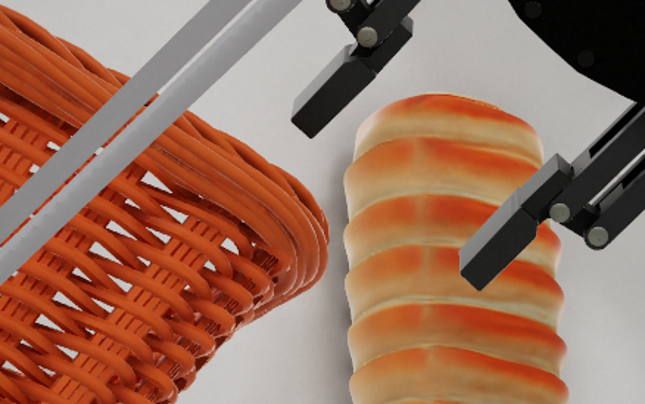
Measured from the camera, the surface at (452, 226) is 94.4 cm away.
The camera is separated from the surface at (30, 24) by 68.0 cm.
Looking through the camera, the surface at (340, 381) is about 95.6 cm away.
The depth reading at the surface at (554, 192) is 73.5 cm.
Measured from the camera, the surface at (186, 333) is 69.7 cm away.
